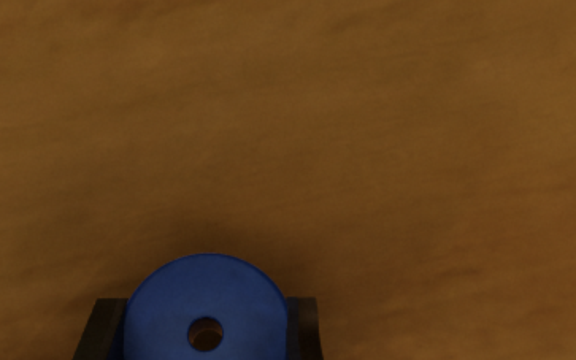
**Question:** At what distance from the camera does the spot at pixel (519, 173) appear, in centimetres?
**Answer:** The depth is 21 cm.

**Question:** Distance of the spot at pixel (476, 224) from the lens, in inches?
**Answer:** Maybe 8 in.

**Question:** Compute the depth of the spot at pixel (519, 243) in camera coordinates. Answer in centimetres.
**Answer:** I'd say 21 cm.

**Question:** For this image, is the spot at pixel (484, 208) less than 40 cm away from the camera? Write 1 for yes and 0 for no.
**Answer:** 1

